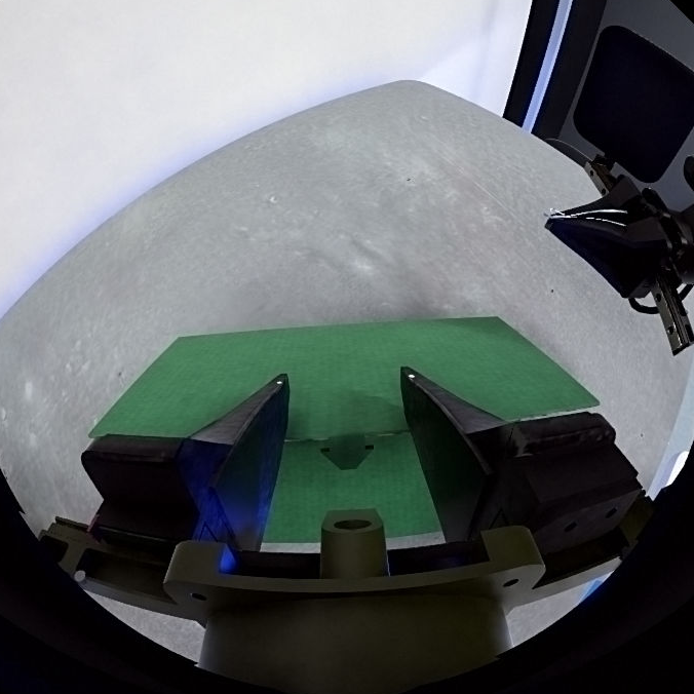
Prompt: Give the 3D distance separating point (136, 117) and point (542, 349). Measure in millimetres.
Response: 621 mm

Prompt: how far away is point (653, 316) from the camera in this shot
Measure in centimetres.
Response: 34.6 cm

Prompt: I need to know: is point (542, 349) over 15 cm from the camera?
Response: yes

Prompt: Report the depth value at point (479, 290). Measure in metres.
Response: 0.355 m

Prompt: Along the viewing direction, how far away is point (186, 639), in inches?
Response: 7.9 in

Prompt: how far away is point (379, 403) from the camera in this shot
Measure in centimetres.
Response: 14.4 cm

